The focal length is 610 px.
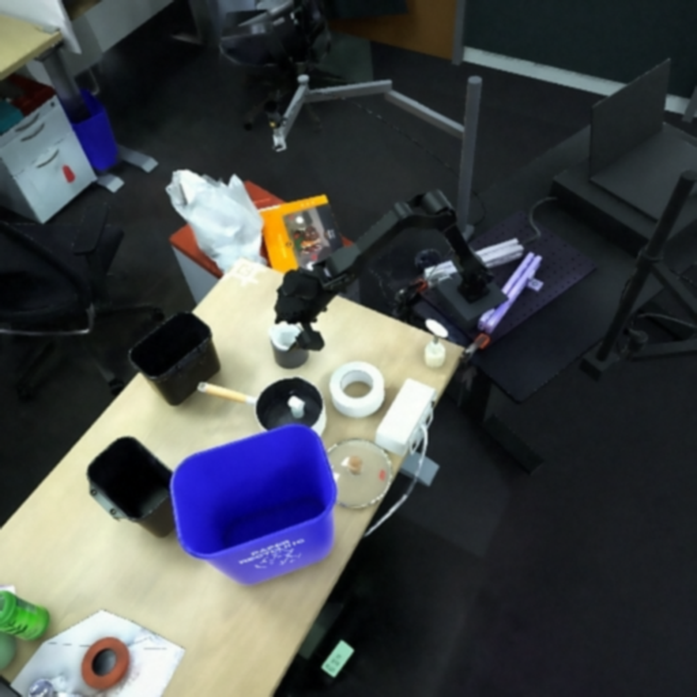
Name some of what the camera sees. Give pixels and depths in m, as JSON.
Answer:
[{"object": "white paper sheet", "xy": [75, 643], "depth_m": 1.260}, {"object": "white plastic bag", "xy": [221, 234], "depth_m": 1.923}, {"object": "black landfill bin", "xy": [127, 478], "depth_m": 1.429}, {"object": "laptop computer", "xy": [625, 127], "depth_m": 1.805}, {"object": "blue paper recycling bin", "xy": [223, 504], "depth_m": 1.317}]

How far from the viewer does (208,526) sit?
1.28m

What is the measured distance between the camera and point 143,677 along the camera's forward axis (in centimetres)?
121.7

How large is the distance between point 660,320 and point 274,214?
1552 millimetres

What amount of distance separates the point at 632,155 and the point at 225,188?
125.9cm

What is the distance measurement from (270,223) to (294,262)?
210 mm

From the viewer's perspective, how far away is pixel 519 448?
214.5 cm

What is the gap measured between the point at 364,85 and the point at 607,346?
3.137 feet

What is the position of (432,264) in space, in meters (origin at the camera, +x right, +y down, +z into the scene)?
(0.243, -0.243, 1.782)

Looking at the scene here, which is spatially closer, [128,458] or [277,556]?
[277,556]

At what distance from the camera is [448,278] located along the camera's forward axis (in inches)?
68.09

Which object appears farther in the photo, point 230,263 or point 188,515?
point 230,263

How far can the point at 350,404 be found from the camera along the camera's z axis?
4.871 feet

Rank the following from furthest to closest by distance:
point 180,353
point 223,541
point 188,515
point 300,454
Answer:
point 180,353 → point 223,541 → point 300,454 → point 188,515

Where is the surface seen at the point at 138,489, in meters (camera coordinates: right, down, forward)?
(-0.495, 0.332, 1.445)

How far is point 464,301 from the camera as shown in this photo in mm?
1664

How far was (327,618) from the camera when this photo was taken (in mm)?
1928

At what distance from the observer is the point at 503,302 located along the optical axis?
165.9 centimetres
